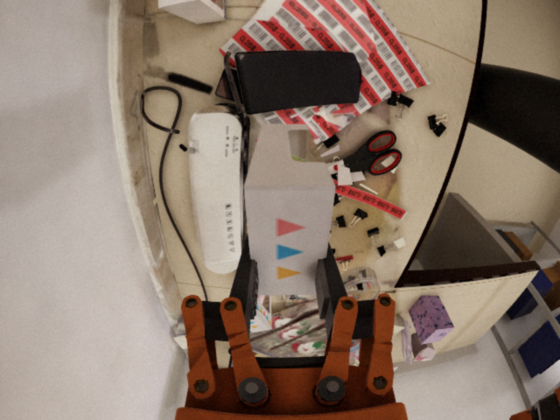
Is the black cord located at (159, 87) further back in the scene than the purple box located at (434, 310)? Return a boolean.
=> False
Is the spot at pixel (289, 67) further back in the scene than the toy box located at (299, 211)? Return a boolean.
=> True
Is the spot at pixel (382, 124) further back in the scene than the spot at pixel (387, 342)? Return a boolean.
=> True
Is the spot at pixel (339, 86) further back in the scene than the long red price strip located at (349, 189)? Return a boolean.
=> False
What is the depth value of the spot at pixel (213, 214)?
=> 40.3 centimeters.
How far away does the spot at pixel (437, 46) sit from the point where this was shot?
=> 30.1 centimeters.
